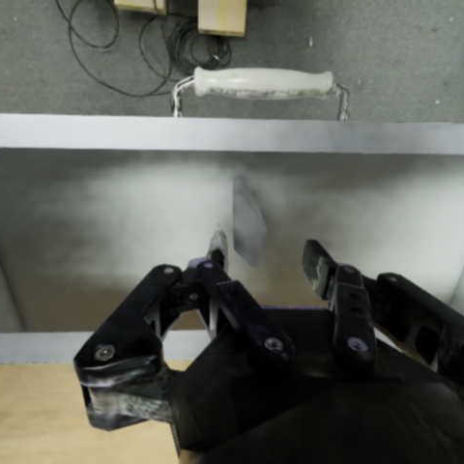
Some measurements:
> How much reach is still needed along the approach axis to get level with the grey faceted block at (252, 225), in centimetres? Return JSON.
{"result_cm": 2.1}
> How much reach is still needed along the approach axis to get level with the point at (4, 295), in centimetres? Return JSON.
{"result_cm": 9.5}
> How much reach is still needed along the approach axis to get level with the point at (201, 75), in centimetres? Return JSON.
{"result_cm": 4.8}
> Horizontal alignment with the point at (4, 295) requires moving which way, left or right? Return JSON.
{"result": "left"}
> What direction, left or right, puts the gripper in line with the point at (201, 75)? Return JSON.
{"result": "left"}
